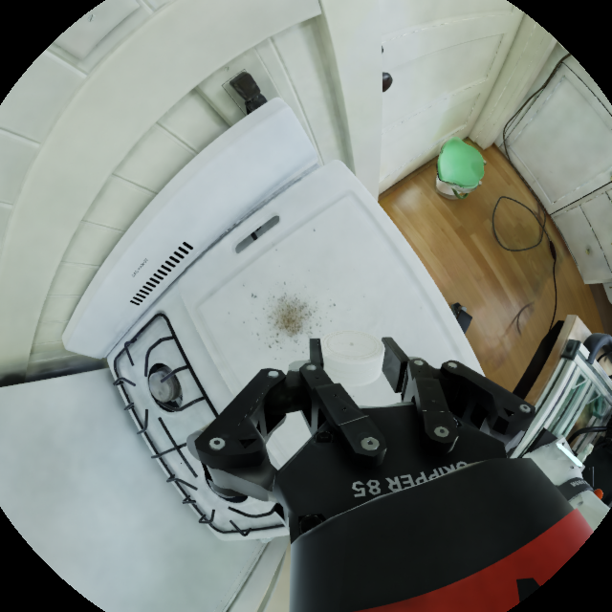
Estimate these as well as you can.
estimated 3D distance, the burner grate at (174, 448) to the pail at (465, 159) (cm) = 141.2
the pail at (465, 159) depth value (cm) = 84.1
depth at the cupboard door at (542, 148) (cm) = 67.6
